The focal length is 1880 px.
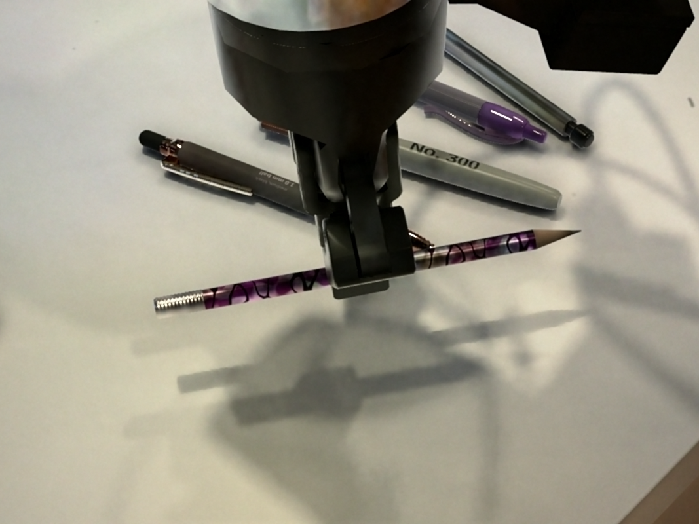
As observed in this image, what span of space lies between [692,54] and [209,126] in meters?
0.214

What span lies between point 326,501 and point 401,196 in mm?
148

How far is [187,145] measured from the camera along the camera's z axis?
2.592ft

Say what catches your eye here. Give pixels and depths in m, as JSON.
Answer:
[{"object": "dark grey writing utensil", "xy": [268, 185], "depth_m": 0.776}, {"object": "thin dark grey pen", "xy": [519, 87], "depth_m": 0.803}, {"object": "grey marker", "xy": [434, 159], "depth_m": 0.777}, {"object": "thin pencil", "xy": [245, 295], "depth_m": 0.705}]

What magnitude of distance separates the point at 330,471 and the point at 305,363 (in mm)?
51

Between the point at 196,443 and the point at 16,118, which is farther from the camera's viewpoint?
the point at 16,118

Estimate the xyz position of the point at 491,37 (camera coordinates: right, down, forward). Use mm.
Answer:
(63, -100, 834)

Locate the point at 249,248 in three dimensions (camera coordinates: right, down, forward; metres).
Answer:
(-0.041, -0.005, 0.769)

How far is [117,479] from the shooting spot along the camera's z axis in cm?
70.5

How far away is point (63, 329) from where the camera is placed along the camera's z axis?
0.749 metres

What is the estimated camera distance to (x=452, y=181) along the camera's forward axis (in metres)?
0.777

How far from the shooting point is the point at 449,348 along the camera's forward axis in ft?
2.407

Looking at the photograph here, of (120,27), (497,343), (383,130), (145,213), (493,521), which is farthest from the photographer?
(120,27)

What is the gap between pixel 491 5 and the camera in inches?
21.88

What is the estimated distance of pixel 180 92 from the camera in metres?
0.824

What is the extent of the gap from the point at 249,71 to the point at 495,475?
0.201 meters

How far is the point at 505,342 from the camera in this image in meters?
0.734

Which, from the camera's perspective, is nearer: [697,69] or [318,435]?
[318,435]
